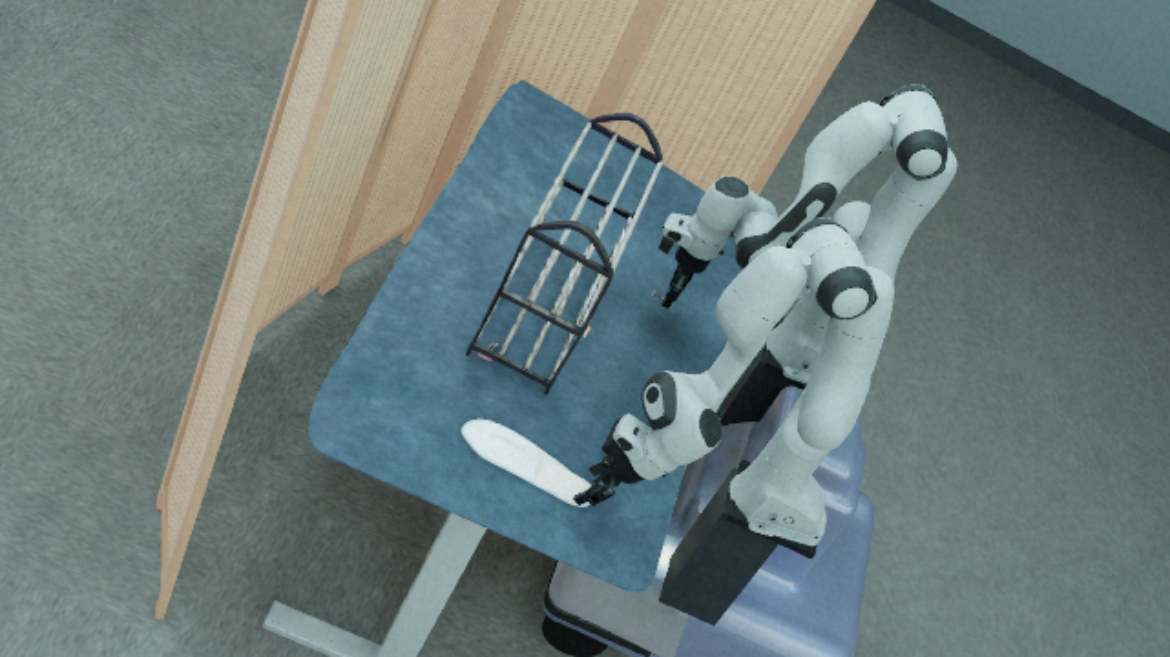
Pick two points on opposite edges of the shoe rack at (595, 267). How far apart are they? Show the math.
True span ≈ 18.3 cm
Edge pixels: (529, 224), (616, 268)
Span in the image = √((616 - 529)² + (268 - 224)²) = 97 px
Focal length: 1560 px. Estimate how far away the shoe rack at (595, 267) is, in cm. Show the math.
Depth = focal length × true span / span in the image = 1560 × 18.3 / 97 = 294.3 cm
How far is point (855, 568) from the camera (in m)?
3.845
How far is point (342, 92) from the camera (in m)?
3.441
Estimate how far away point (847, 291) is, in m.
2.736
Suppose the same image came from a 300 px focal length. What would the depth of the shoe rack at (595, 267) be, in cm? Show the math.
Depth = focal length × true span / span in the image = 300 × 18.3 / 97 = 56.6 cm
